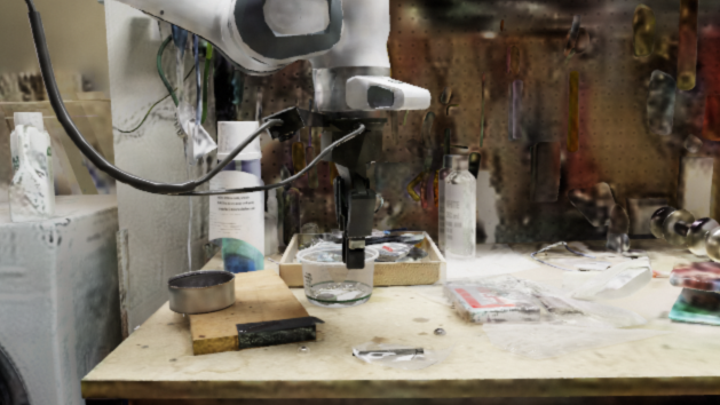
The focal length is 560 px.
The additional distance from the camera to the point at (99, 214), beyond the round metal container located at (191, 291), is 64.5 centimetres.
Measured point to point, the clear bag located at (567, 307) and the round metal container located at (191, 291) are 46.0 centimetres apart.
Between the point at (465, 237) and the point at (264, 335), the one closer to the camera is the point at (264, 335).
